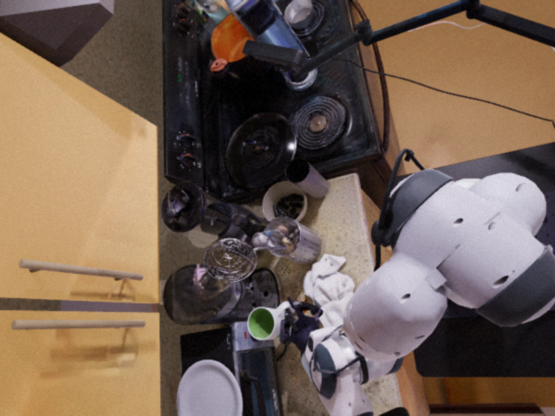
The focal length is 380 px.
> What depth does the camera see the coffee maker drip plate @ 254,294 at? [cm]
Around 129.0 cm
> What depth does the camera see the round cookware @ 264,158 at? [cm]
Around 130.7 cm
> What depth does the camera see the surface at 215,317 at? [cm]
Around 102.1 cm
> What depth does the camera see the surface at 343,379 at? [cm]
Around 71.2 cm
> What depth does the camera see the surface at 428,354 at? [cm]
Around 109.3 cm
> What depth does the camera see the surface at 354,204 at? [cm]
Around 123.4 cm
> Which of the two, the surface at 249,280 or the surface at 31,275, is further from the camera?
The surface at 249,280
